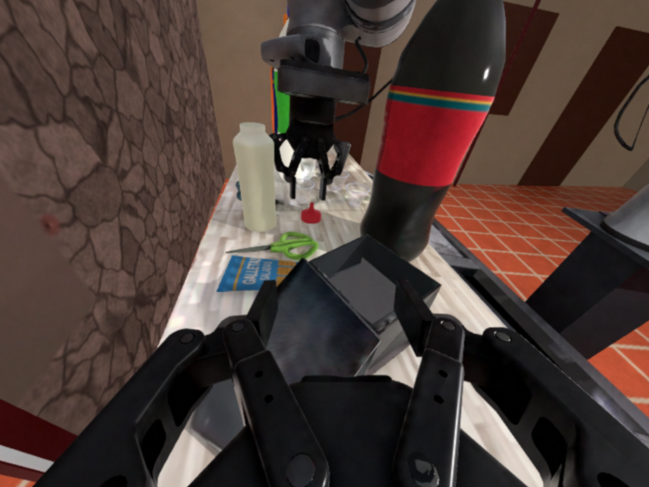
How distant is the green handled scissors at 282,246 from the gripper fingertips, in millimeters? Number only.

211

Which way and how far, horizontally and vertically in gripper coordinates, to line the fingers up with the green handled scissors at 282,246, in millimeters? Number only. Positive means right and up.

[-71, -48]

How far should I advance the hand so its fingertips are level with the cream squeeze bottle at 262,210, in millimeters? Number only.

229

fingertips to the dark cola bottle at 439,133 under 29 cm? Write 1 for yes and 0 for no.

1

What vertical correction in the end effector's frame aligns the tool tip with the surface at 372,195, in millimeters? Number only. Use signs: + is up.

29

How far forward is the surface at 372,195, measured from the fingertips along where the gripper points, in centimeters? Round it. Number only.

19

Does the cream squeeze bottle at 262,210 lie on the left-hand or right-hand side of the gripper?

left

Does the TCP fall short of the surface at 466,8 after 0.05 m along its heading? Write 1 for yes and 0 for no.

1

